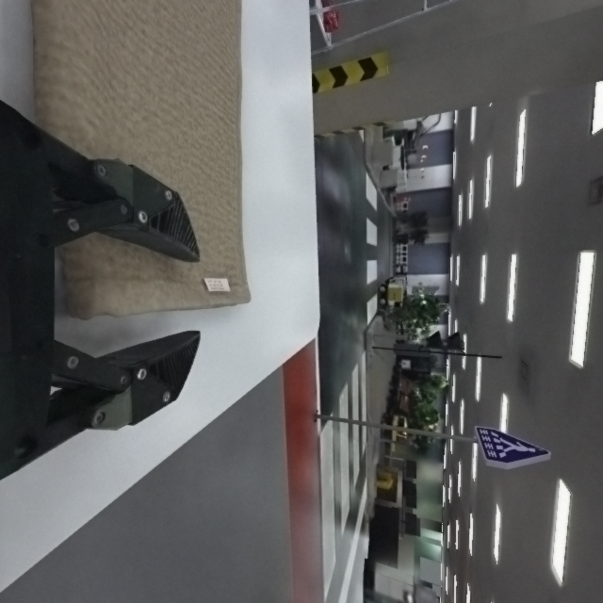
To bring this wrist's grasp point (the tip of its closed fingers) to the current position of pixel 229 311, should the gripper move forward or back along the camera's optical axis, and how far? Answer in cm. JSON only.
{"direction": "forward", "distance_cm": 7.7}

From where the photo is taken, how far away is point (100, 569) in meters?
0.957

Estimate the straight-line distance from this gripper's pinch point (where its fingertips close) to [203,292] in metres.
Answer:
0.018

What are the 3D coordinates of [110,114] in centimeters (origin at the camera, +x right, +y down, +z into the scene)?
(-10.3, -10.1, 15.7)

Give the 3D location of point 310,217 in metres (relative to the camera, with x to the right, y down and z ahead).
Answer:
(0.015, -0.141, 0.487)

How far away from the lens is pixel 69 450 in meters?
0.151

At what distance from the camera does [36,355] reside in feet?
0.220

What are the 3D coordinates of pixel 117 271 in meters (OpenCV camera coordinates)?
(-0.090, -0.015, 0.143)

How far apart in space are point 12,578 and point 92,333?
0.111m

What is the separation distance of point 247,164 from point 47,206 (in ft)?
0.869

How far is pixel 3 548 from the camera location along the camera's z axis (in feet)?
0.416

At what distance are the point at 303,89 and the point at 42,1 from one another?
39.9cm

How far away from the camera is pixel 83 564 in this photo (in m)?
0.907

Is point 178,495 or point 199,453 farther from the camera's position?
point 199,453

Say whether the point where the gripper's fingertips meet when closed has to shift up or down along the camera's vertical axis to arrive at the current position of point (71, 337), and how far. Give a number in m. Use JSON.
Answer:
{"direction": "down", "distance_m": 0.022}

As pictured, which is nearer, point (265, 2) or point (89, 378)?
point (89, 378)

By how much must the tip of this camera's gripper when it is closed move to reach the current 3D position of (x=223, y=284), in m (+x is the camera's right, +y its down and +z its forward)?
(0.008, -0.011, 0.042)

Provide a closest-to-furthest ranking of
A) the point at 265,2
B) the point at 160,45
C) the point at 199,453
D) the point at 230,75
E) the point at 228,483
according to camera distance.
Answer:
the point at 160,45
the point at 230,75
the point at 265,2
the point at 199,453
the point at 228,483

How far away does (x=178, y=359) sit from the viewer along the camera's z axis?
156 millimetres

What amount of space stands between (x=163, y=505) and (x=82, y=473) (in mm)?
1359

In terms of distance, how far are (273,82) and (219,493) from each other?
1.798 meters

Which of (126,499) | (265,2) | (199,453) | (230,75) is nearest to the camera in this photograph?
(230,75)

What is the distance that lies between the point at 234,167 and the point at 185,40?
8.8 cm

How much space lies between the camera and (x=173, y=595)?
1.257 m

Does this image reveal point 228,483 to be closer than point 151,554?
No

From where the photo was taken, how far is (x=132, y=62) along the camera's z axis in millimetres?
173

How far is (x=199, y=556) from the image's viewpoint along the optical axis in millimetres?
1407
